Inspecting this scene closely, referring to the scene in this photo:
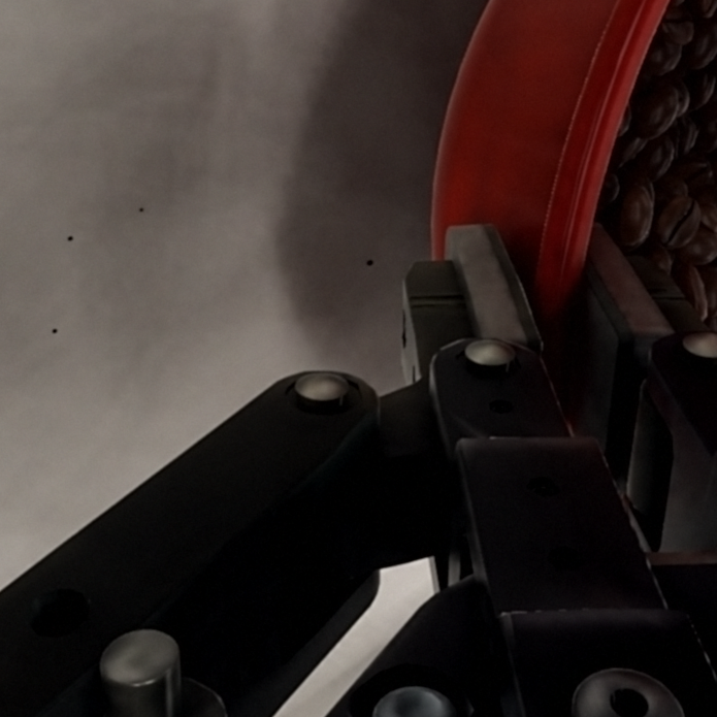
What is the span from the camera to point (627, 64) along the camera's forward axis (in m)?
0.14

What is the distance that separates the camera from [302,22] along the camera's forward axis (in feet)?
0.65

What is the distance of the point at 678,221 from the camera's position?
8.79 inches

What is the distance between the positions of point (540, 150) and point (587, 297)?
0.94 inches

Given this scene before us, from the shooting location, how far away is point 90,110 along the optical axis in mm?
177

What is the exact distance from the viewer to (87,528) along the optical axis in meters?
0.10

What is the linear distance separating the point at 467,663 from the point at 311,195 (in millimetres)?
138

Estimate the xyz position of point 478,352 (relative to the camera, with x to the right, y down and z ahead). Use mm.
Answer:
(12, -1, 124)

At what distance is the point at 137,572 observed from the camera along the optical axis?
0.10 m

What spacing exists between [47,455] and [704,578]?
5.02 inches

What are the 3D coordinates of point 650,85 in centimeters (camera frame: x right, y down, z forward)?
(5.3, -4.9, 21.3)

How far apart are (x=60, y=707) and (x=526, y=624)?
34 mm

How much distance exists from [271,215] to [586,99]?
82 millimetres

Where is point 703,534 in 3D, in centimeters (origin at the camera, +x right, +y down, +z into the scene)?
(3.3, 1.7, 11.4)

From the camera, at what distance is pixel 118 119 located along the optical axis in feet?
0.59

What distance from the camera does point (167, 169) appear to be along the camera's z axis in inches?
7.51

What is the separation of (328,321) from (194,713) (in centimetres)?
14.4

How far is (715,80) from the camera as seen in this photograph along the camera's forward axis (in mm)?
223
